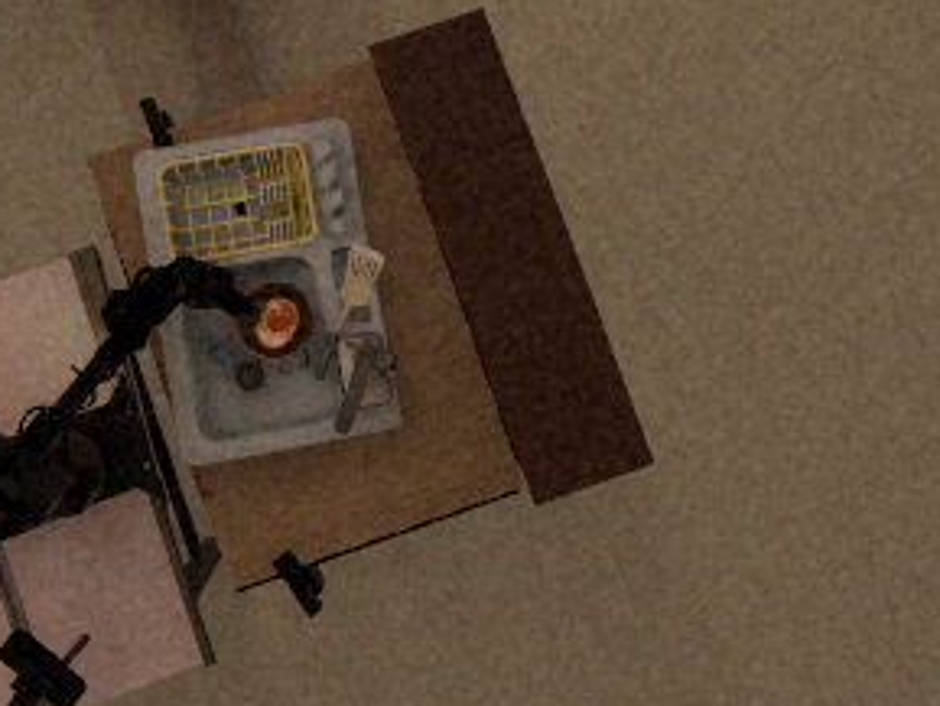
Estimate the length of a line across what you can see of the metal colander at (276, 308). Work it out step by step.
Physical size: about 9.9 cm
Edges: (252, 353), (291, 283)
Size in pixels = sqrt((291 - 252)^2 + (353 - 283)^2) = 80 px
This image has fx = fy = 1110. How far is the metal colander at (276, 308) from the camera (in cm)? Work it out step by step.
Distance = focal length * physical size / size in pixels = 1110 * 9.9 / 80 = 137.4 cm
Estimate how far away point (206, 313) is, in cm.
141.5
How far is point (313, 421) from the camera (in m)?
1.358
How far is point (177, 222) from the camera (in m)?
1.416
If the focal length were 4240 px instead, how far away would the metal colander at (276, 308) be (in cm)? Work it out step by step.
Distance = focal length * physical size / size in pixels = 4240 * 9.9 / 80 = 524.7 cm
